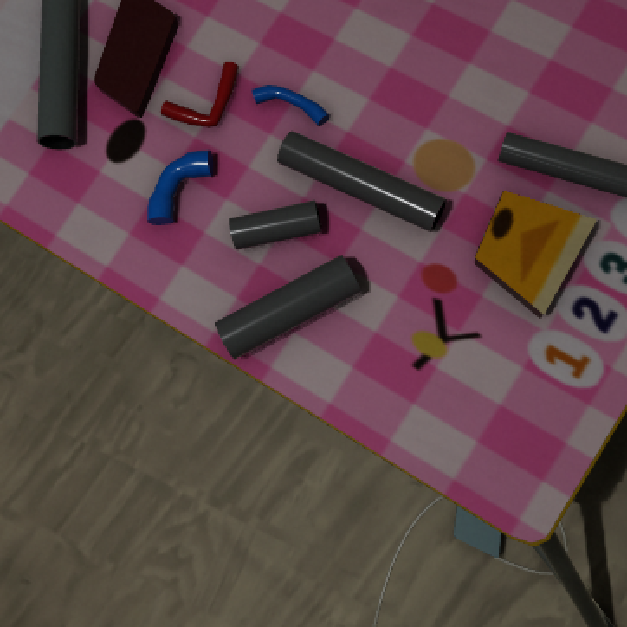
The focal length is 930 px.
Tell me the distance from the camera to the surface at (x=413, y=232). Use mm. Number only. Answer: 672
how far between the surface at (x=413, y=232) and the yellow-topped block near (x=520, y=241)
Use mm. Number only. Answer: 77
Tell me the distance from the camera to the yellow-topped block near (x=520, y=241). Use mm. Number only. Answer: 642
